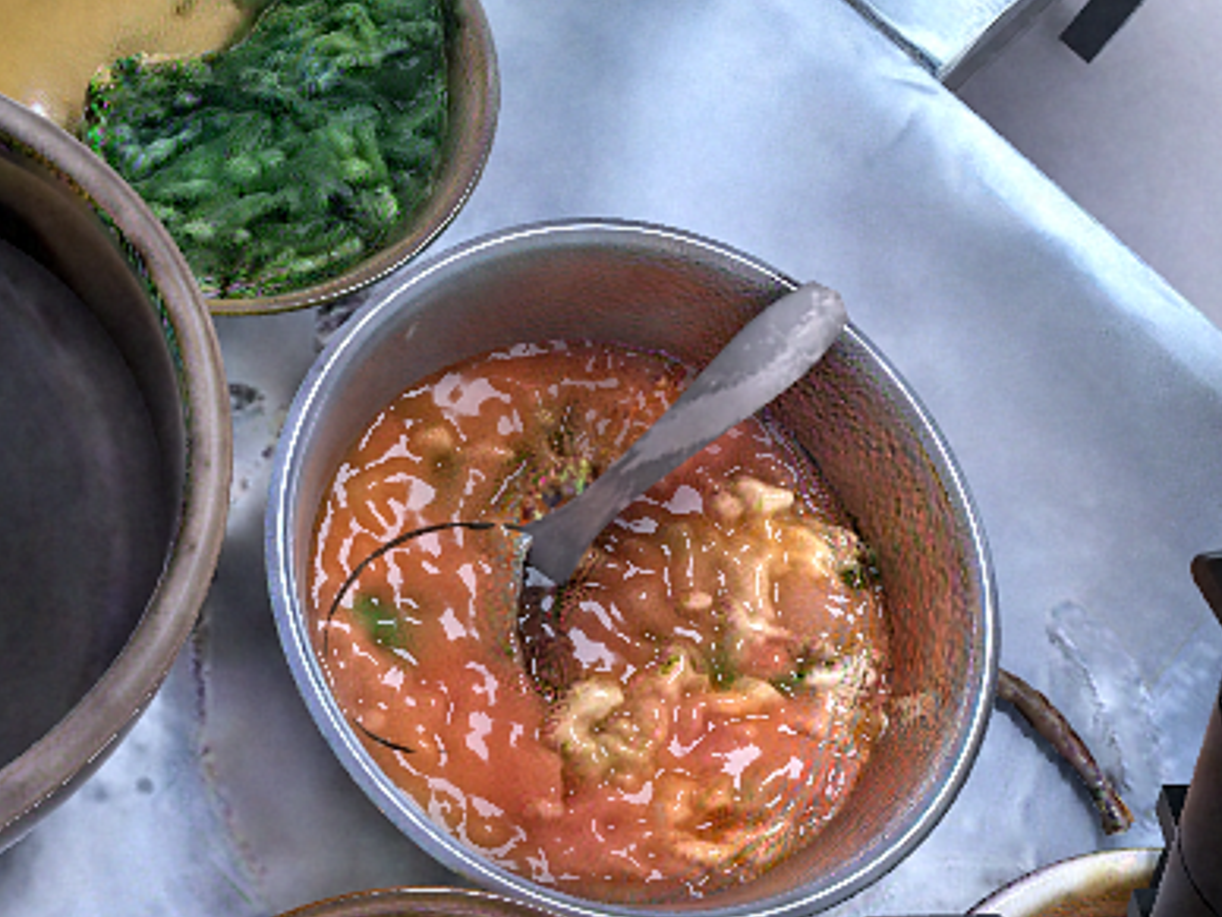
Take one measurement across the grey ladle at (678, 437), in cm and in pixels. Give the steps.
True size ≈ 13.3 cm
Edges: (529, 559), (843, 303)
Size in pixels = sqrt((843 - 529)^2 + (559 - 303)^2) = 405 px
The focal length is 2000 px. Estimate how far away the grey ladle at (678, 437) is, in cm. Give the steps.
Distance = focal length * true size / size in pixels = 2000 * 13.3 / 405 = 65.7 cm
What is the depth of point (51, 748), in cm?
46.7
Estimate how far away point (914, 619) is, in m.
0.652
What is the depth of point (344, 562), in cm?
63.8
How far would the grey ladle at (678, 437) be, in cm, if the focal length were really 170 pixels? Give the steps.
Distance = focal length * true size / size in pixels = 170 * 13.3 / 405 = 5.6 cm
